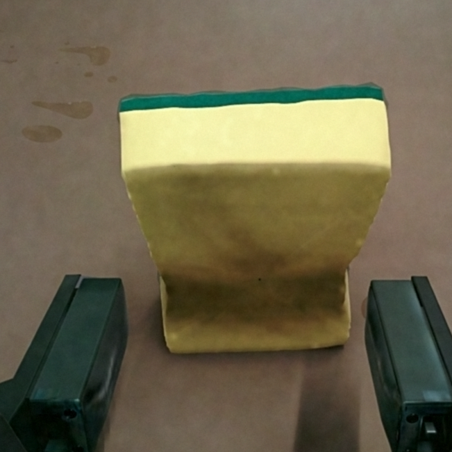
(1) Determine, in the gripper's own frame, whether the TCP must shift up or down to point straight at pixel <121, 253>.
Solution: down
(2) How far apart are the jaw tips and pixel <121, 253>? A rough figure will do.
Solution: approximately 9 centimeters
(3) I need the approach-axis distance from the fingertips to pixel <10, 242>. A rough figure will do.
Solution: approximately 6 centimeters
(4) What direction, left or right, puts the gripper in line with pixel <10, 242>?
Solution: left
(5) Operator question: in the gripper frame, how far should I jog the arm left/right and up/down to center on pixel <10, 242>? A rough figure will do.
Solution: left: 10 centimeters, down: 2 centimeters
